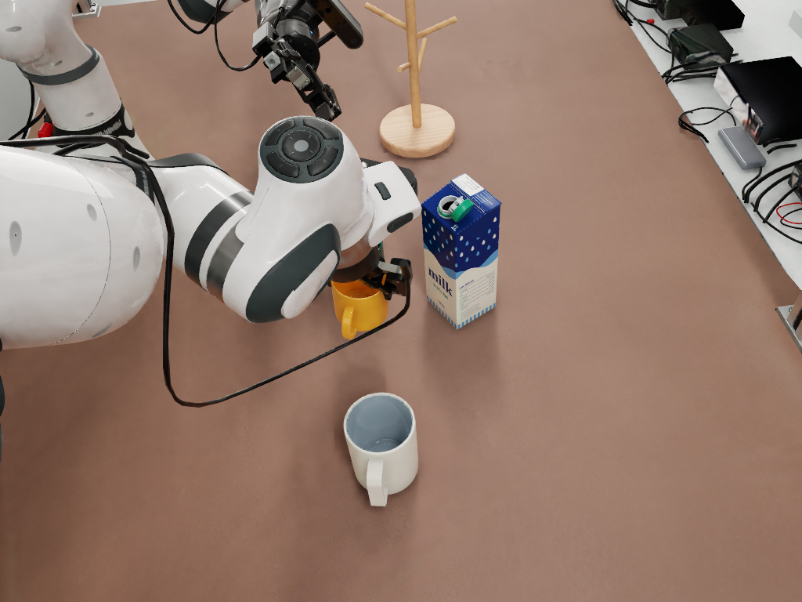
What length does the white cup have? I make the white cup about 0.12 m.
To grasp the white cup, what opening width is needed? Approximately 0.08 m.
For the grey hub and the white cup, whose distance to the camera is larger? the grey hub
